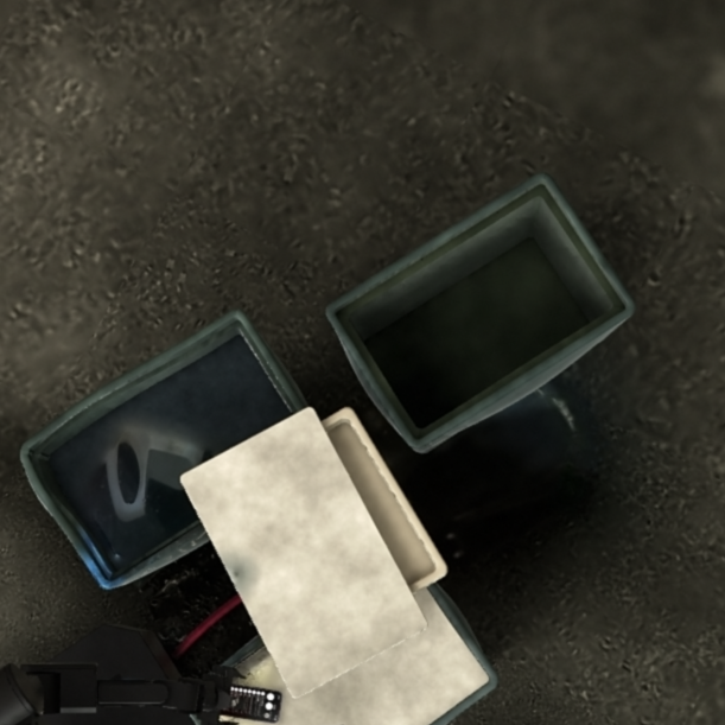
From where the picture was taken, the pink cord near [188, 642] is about 4.59 meters away.
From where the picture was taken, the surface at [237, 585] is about 4.09 meters away.
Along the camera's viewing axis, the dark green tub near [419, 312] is 4.68 meters out.
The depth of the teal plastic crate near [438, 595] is 4.17 meters.
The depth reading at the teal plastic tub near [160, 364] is 4.30 meters.
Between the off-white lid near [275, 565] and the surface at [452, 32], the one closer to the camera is the off-white lid near [275, 565].
